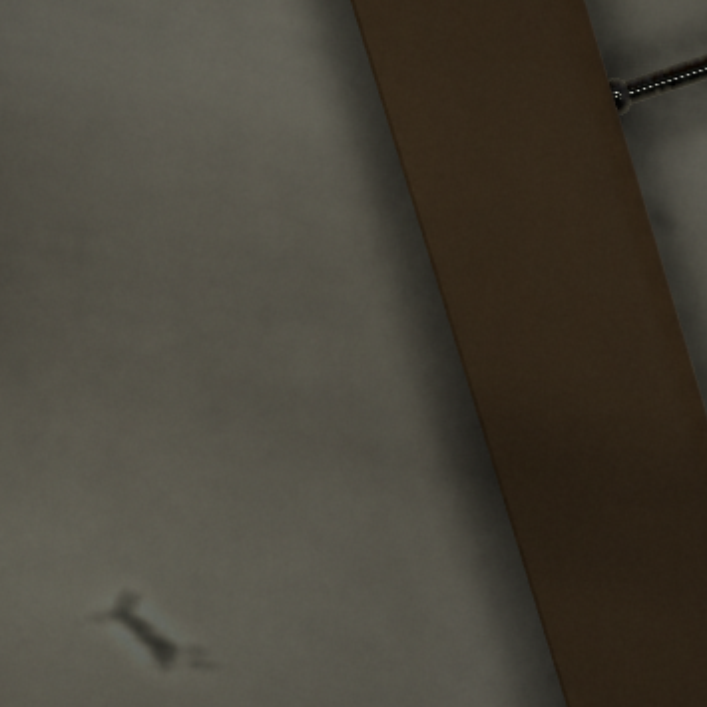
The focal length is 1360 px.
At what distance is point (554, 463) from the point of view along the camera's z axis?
17.2 cm

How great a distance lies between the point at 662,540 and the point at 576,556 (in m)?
0.011

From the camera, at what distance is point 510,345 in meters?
0.172

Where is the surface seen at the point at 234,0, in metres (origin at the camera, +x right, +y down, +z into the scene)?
(-0.016, -0.048, 0.190)

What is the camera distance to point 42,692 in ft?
0.636

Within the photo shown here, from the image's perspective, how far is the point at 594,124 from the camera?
6.71 inches

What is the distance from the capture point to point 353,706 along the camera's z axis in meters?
0.191

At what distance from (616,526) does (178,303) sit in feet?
0.223

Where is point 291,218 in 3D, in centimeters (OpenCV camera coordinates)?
(-0.9, -1.9, 19.0)

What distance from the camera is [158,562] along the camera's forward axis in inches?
7.58

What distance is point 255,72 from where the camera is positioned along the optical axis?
190 mm

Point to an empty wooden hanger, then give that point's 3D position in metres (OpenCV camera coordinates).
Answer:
[471, 52], at (0.015, -0.037, 0.171)

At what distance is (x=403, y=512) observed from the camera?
190mm
